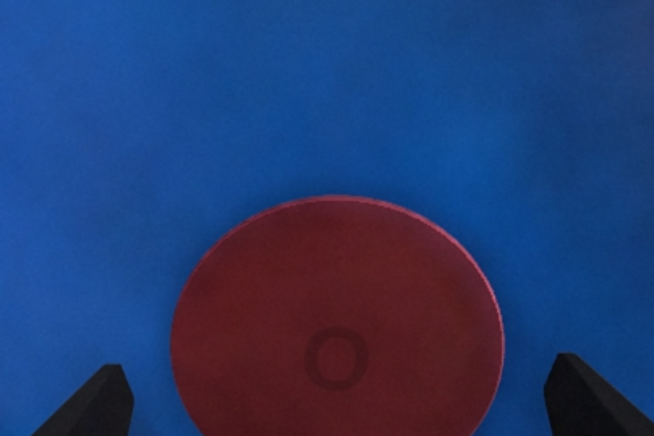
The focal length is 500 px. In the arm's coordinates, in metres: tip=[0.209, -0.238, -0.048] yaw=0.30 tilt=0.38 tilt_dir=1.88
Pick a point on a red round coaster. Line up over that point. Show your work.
Red round coaster: pixel (277, 318)
Going straight down, the gripper lands at: (337, 315)
Gap right in the image ≈ -0.016 m
Gap up in the image ≈ -0.001 m
Image right, in the arm's axes = (cos(yaw), sin(yaw)) = (cos(0.30), sin(0.30)) = (0.955, 0.296)
Image up, in the arm's axes = (-sin(yaw), cos(yaw)) = (-0.296, 0.955)
Move = gap right × image right + gap up × image up = -0.016 × (0.955, 0.296) + (-0.001) × (-0.296, 0.955) = (-0.015, -0.006) m
Goal = tip + move = (0.209, -0.238) + (-0.015, -0.006) = (0.194, -0.244) m
Distance to move = √((-0.015)² + (-0.006)²) = 0.016 m
Lined up before the move (within 0.02 m)? 0.016 < 0.02, so yes
